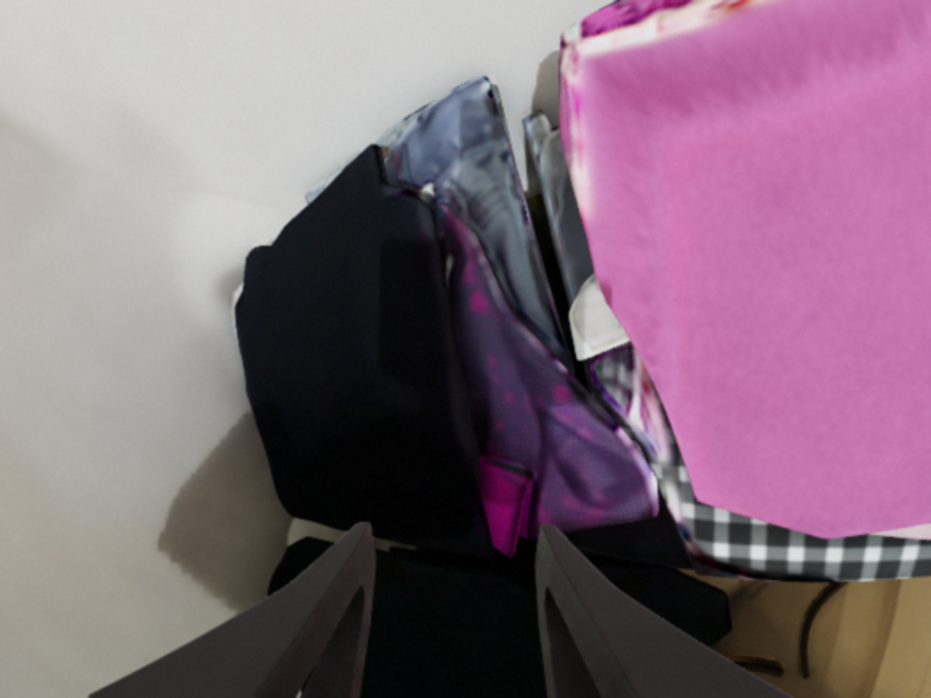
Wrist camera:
- Describe the move, relative to the hand, that would put the fingertips at the dark cord. In cm, please.
- 28.5 centimeters to the right, 17.8 centimeters down and 8.2 centimeters forward.
- Describe the move, relative to the hand, that would put the fingertips at the surface at (x=885, y=263). In cm, please.
- 14.7 centimeters to the right, 6.7 centimeters up and 3.7 centimeters forward.
- Describe the move, relative to the hand, that would put the fingertips at the surface at (x=777, y=154). In cm, please.
- 11.5 centimeters to the right, 9.8 centimeters up and 7.0 centimeters forward.
- Find the distance between the surface at (x=115, y=306) and the camera. In cm, please.
- 34.2 centimeters.
- The surface at (x=115, y=306), relative to the gripper: left side or right side?
- Left.
